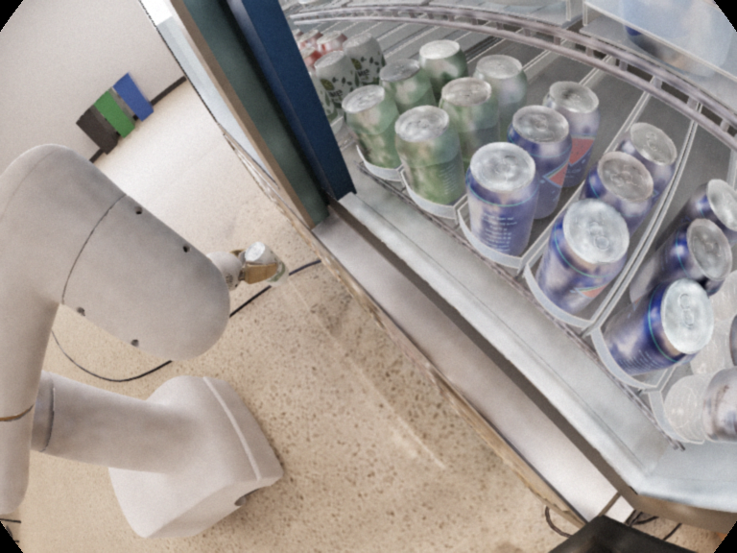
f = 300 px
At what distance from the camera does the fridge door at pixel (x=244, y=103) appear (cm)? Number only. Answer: 31.9
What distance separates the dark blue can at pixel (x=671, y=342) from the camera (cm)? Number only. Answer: 12.6
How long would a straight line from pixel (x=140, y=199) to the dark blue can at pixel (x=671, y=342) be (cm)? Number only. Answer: 263.3
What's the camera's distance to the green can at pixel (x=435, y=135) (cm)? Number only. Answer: 25.2
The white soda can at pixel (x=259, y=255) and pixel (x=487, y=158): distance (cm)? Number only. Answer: 55.4
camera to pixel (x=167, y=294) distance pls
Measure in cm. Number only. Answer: 17.8
